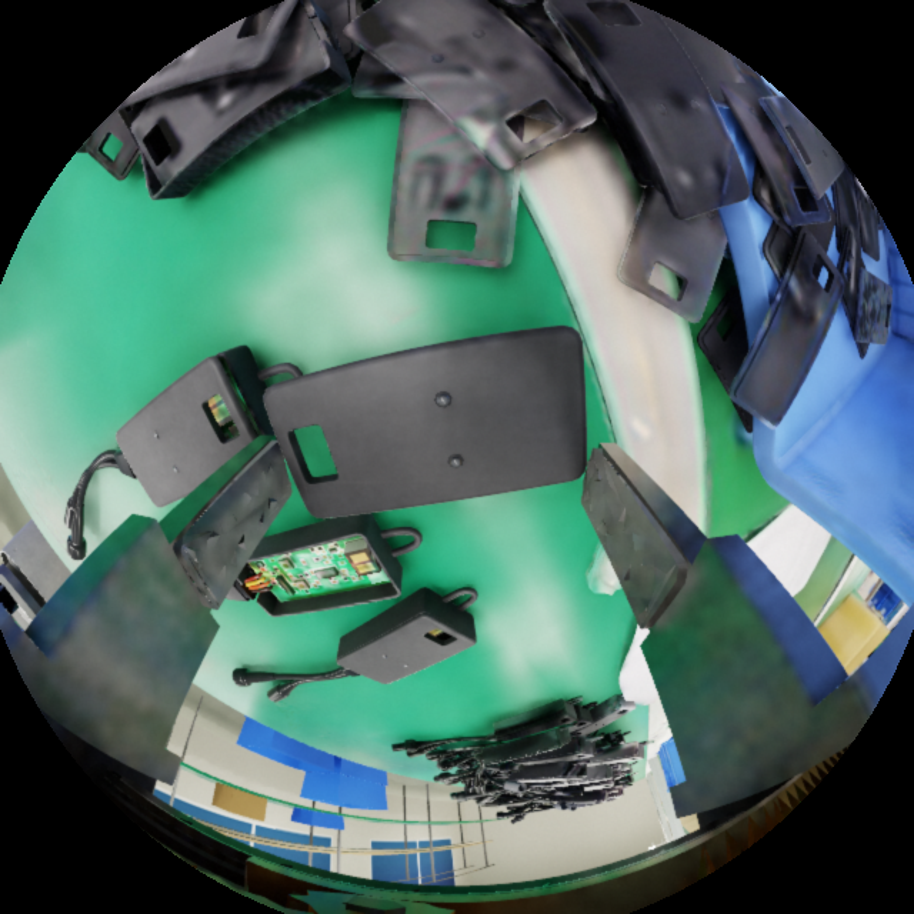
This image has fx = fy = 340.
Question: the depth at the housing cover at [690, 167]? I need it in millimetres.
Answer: 45 mm

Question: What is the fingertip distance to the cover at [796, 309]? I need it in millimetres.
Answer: 124 mm

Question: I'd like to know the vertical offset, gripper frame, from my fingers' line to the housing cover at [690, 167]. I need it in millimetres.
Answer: up by 78 mm

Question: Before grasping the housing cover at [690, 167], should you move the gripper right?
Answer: yes

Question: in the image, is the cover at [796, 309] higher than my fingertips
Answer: yes

